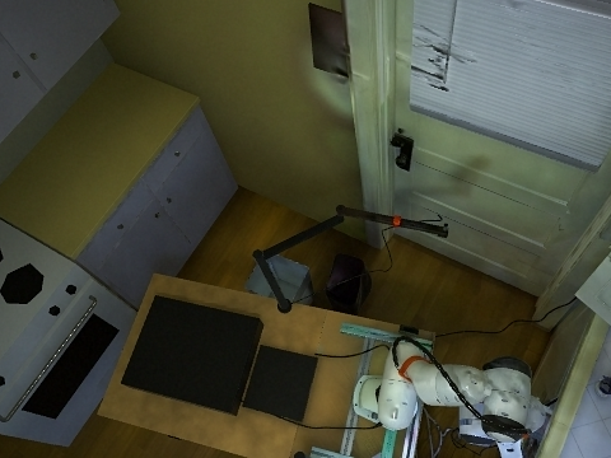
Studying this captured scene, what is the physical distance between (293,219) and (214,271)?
0.57 meters

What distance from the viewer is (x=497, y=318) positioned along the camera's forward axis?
113.54 inches

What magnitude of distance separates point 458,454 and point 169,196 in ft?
6.34

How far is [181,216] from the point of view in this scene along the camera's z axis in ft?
9.93

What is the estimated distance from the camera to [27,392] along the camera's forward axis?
2306 mm

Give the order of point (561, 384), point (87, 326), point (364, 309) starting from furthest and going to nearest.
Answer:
point (364, 309), point (87, 326), point (561, 384)

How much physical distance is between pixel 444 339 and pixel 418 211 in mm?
690

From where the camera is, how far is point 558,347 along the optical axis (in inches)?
94.70

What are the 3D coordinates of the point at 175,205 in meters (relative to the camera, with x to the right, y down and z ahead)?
(-0.701, -0.127, 2.927)

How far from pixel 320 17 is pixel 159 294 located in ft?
4.20

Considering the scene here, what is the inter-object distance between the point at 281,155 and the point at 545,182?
1.28m

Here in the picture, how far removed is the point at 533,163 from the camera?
2.04 metres

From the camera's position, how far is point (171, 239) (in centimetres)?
303.1

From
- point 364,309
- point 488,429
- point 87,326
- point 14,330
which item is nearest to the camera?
point 488,429

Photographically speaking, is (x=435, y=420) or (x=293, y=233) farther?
(x=293, y=233)

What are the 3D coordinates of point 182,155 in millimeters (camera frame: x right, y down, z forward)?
(-633, -377, 2806)

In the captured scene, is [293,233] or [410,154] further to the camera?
[293,233]

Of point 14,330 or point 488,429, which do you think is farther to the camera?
point 14,330

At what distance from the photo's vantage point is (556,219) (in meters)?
2.25

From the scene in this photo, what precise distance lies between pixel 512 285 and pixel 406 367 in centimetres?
163.2

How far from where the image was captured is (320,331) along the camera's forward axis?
83.70 inches

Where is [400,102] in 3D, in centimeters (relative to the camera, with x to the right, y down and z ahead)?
(37.6, -50.3, 215.8)

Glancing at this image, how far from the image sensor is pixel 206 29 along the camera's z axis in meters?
2.21
